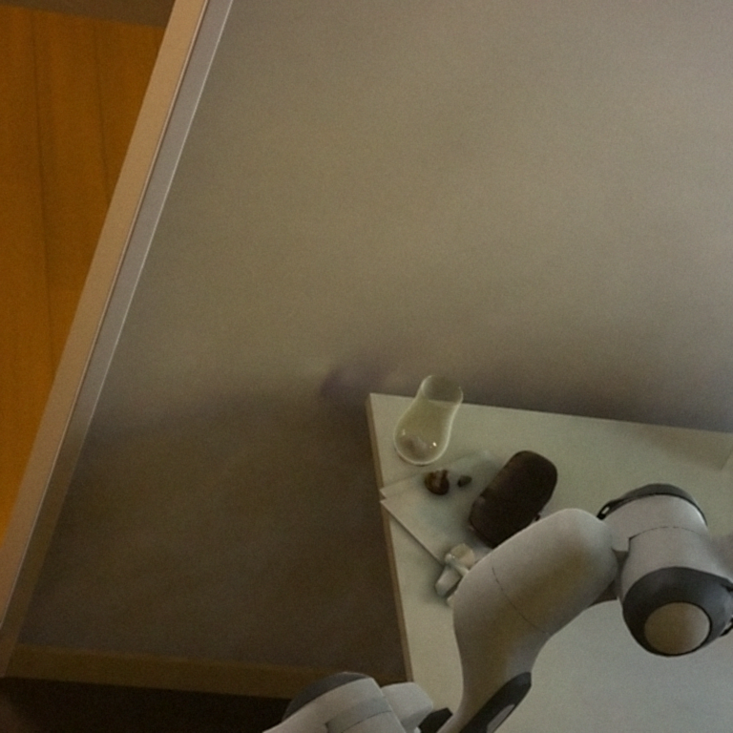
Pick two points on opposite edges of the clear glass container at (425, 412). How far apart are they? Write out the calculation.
Real span ≈ 6.3 cm
Opposite edges: (406, 410), (450, 432)
Apparent span = √((450 − 406)² + (432 − 410)²) = 49 px
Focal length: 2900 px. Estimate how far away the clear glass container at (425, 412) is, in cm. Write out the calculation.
Distance = focal length × real span ÷ apparent span = 2900 × 6.3 ÷ 49 = 372.9 cm
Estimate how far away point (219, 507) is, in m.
4.035
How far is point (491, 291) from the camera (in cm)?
377.1
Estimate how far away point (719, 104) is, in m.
3.567
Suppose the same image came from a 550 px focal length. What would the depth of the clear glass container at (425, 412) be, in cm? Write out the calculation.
Distance = focal length × real span ÷ apparent span = 550 × 6.3 ÷ 49 = 70.7 cm
